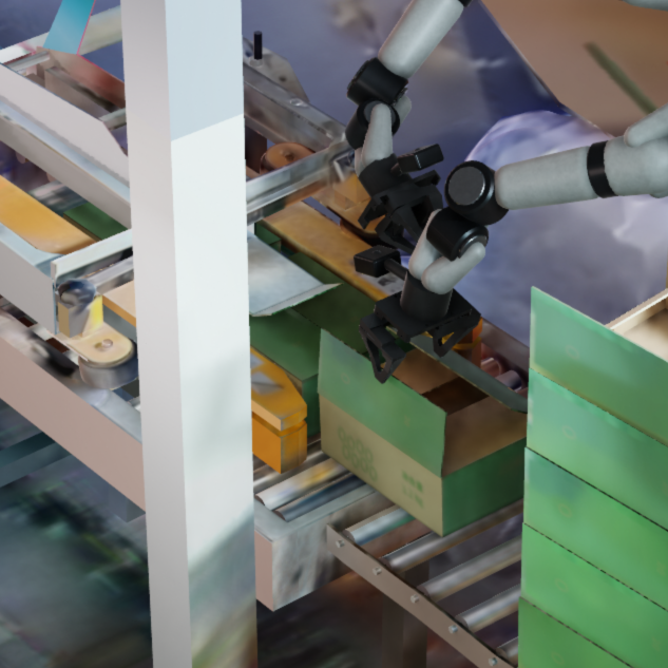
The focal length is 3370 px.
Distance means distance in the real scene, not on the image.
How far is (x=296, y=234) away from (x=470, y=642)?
754 mm

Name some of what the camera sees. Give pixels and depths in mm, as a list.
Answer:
- box taping machine [45,261]: 4268 mm
- green cardboard box [555,425]: 3078 mm

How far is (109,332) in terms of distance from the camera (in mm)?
4279

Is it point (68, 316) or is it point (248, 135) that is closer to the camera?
point (68, 316)

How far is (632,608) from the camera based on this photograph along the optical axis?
310.5 centimetres

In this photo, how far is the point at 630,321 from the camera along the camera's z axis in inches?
124.20

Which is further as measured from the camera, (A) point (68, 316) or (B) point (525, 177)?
(A) point (68, 316)

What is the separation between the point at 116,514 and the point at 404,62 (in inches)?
49.12

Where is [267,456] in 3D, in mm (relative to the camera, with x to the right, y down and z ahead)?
(-82, 151, 4171)

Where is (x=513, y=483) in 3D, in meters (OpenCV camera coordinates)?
(0.218, 0.182, 4.101)

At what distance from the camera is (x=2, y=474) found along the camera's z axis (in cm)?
501.6

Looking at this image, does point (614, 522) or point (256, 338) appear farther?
point (256, 338)

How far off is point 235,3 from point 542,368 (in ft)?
1.413

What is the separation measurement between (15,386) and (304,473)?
0.480 m

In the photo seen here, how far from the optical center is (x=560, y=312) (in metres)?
3.004

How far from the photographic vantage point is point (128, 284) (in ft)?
14.328

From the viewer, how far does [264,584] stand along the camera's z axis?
161.69 inches

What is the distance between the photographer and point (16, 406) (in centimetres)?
446.2
